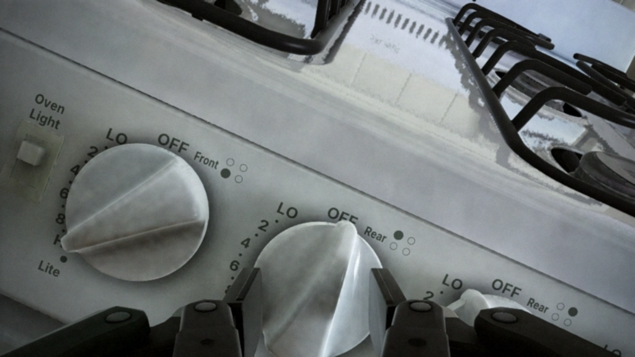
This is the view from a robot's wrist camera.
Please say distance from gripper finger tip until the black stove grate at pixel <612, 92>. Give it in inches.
11.0 inches
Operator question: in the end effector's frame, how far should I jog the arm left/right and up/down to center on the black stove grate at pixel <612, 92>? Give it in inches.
Right: 7.9 inches and up: 3.2 inches
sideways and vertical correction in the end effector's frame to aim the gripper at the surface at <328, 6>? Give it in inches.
Right: 0.3 inches and up: 4.7 inches
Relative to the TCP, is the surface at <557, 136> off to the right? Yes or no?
Yes
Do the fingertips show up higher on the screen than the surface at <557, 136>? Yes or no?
No
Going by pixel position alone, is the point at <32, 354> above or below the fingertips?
Below
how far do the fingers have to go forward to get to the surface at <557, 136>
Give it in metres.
0.243 metres
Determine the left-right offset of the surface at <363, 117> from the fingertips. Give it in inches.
Right: 0.7 inches
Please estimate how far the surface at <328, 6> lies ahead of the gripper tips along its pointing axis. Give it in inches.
3.9 inches
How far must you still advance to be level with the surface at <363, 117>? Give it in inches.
1.1 inches
